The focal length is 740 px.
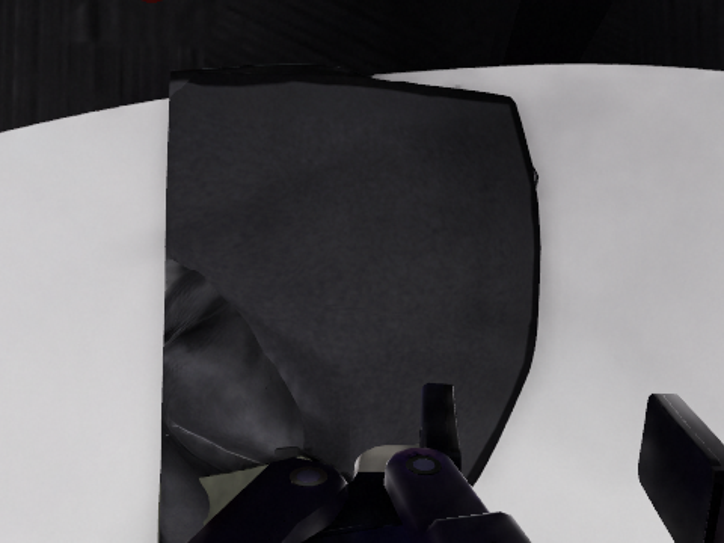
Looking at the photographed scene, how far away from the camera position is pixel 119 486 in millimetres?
296

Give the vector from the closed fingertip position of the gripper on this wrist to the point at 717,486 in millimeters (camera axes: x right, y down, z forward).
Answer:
(20, 3, -42)

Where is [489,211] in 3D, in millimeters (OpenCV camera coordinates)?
(49, -23, 285)

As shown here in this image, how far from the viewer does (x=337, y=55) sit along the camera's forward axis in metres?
1.069

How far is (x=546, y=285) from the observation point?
0.947 ft

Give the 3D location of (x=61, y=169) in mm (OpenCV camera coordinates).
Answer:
(-122, -41, 309)

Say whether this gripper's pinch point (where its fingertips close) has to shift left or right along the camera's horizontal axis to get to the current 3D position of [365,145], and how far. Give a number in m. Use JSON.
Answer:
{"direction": "left", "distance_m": 0.040}

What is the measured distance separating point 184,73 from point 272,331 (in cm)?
11.1

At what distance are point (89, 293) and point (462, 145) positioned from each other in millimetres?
159

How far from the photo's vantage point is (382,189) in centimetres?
28.7

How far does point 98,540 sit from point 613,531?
0.198 m

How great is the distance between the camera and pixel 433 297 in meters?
0.279

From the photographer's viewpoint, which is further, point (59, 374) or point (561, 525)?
point (59, 374)

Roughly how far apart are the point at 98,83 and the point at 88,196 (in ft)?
2.839

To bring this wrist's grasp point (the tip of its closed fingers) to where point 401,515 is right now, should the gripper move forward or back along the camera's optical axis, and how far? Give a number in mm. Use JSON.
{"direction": "back", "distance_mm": 56}

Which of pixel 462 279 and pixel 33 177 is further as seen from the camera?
pixel 33 177

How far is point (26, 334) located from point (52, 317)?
0.47 inches

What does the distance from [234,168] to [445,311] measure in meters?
0.100

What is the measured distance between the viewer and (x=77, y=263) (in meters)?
0.305

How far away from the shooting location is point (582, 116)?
0.293m

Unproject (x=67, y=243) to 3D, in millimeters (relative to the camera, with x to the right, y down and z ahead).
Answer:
(-118, -11, 306)

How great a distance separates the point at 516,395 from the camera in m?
0.279

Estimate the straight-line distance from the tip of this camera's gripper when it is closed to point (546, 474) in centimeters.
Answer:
12.6

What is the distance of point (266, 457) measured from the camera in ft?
0.933
